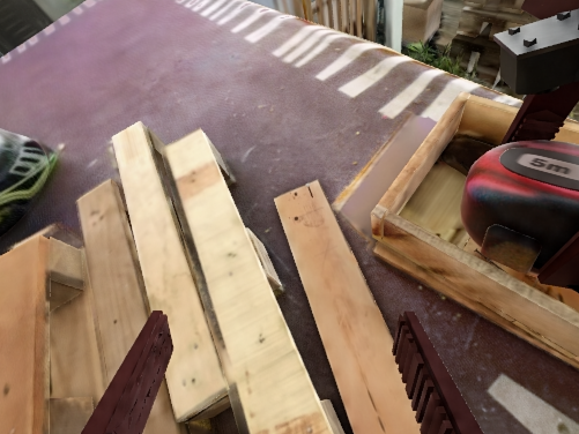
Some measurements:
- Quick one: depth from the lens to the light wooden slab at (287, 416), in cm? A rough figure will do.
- 33 cm or so.
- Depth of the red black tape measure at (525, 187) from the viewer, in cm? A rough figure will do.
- Around 15 cm.
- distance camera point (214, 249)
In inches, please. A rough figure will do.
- Roughly 17 in from the viewpoint.
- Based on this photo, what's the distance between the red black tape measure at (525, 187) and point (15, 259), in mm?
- Around 591 mm.
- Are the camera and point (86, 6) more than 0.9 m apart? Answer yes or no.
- Yes.
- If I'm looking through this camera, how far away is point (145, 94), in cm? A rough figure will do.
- Somewhere near 83 cm.
